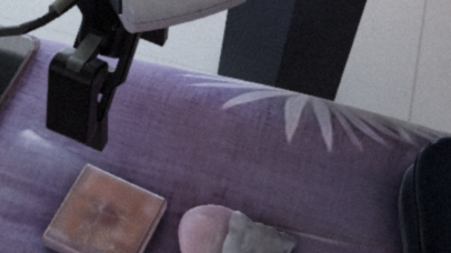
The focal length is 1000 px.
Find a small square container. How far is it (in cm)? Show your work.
Location: (84, 229)
Opposite edges: (63, 201), (147, 243)
Size in pixels = sqrt((147 - 63)^2 + (243 - 201)^2) = 94 px
Physical size ≈ 6.9 cm
Distance = focal length * physical size / size in pixels = 1000 * 6.9 / 94 = 73.4 cm
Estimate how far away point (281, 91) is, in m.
0.857
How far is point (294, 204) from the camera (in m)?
0.755
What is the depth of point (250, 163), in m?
0.775
